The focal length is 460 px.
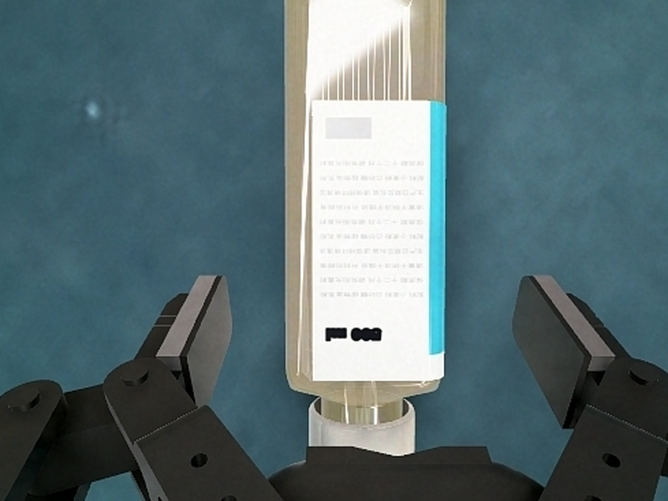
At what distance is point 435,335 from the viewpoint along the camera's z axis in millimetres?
162

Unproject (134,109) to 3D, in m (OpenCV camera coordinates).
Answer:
(-0.092, -0.065, 0.214)

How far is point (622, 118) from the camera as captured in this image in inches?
8.30

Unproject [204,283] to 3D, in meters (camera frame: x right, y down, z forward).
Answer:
(-0.035, 0.009, 0.126)

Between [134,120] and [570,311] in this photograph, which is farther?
[134,120]

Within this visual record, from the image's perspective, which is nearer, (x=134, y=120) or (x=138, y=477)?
(x=138, y=477)

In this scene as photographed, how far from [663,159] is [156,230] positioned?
237mm

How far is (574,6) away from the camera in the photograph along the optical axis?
209 mm

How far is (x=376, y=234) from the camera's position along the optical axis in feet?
0.524

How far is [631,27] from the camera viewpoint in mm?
209

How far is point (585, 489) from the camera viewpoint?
65 millimetres

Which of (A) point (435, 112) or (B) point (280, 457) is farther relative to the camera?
(B) point (280, 457)

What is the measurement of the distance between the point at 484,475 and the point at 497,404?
0.157m

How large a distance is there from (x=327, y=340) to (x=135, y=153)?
0.424 ft

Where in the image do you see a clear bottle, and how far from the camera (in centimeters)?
(372,127), 15.8 centimeters

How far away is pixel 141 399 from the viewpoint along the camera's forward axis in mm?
87

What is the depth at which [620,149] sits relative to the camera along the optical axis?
0.211 metres

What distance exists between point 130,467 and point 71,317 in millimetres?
148
